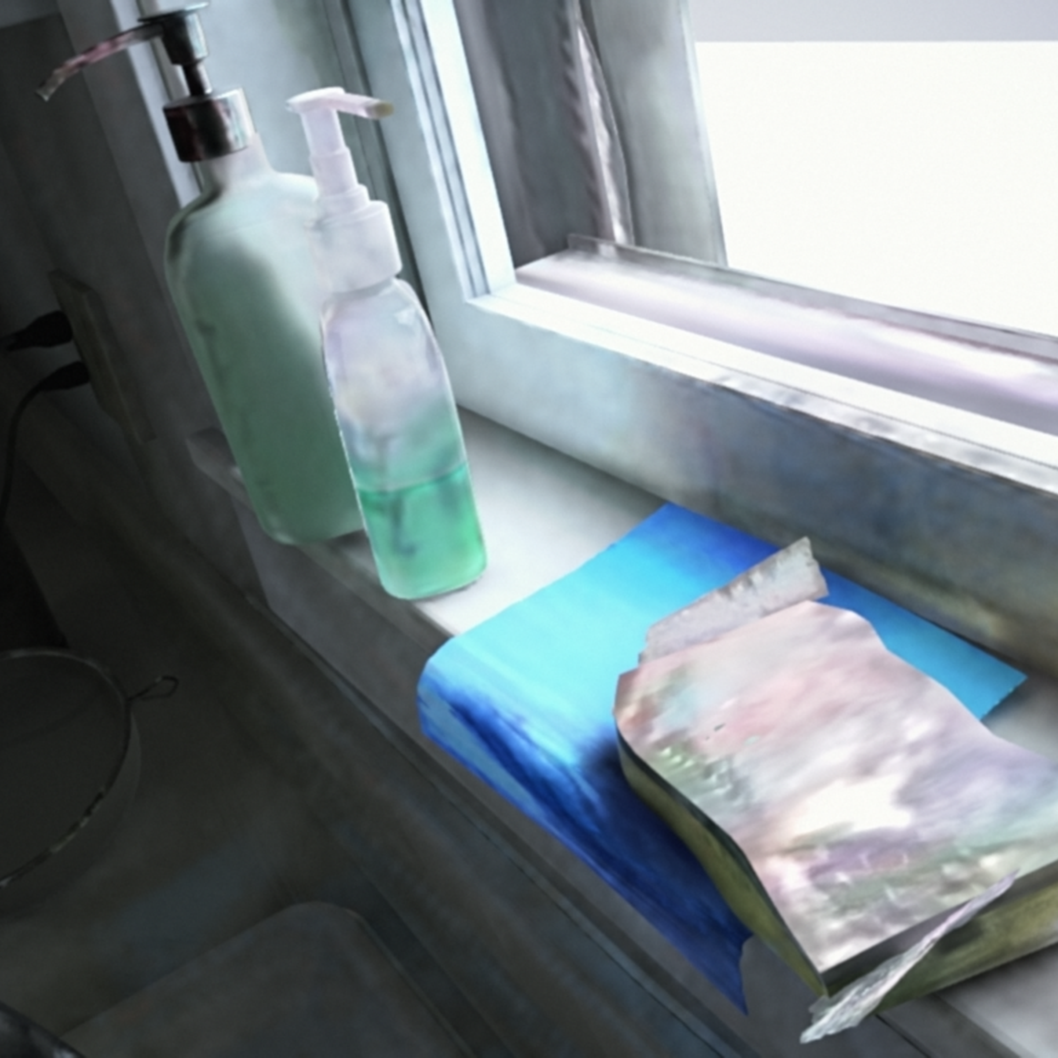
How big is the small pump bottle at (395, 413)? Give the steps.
Real span ≈ 10.8 cm
Opposite edges: (364, 288), (440, 592)
Span in the image = √((440 - 364)² + (592 - 288)²) = 313 px
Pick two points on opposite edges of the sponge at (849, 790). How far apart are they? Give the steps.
Real span ≈ 7.2 cm
Opposite edges: (713, 882), (969, 711)
Span in the image = √((969 - 713)² + (882 - 711)²) = 308 px
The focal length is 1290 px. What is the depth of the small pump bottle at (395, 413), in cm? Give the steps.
Depth = focal length · real span / span in the image = 1290 · 10.8 / 313 = 44.5 cm
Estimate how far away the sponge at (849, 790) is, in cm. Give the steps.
Depth = focal length · real span / span in the image = 1290 · 7.2 / 308 = 30.2 cm
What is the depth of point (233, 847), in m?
0.78
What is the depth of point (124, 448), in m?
1.10
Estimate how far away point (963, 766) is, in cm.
28.8
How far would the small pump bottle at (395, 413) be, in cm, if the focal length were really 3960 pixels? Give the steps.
Depth = focal length · real span / span in the image = 3960 · 10.8 / 313 = 136.6 cm
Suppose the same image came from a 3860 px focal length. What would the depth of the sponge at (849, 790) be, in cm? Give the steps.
Depth = focal length · real span / span in the image = 3860 · 7.2 / 308 = 90.2 cm
